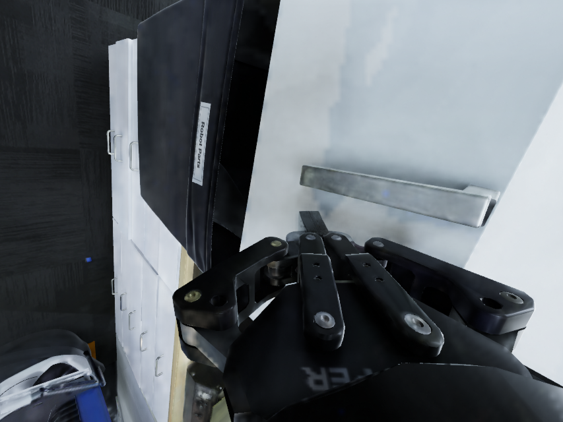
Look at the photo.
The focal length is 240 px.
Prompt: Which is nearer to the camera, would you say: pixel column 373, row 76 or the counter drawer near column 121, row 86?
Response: Pixel column 373, row 76

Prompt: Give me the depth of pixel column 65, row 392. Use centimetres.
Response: 102.0 cm

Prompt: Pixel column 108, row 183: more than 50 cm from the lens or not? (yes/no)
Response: Yes

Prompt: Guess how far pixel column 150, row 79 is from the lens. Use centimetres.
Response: 38.7 cm

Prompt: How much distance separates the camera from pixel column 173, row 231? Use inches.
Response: 14.7 in

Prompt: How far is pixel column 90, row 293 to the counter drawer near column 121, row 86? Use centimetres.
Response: 118.6 cm

